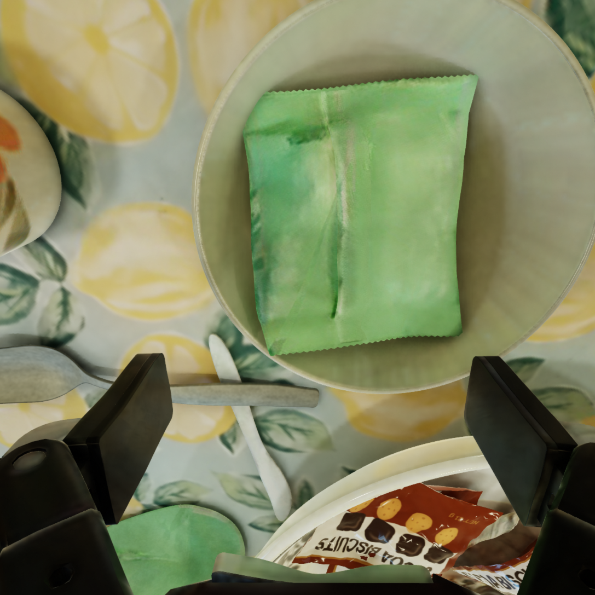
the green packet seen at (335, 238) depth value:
15.3 cm
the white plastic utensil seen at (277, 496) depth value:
28.4 cm
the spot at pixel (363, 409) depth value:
25.5 cm
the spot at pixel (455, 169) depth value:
16.1 cm
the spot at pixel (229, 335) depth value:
23.9 cm
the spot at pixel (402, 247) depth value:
16.0 cm
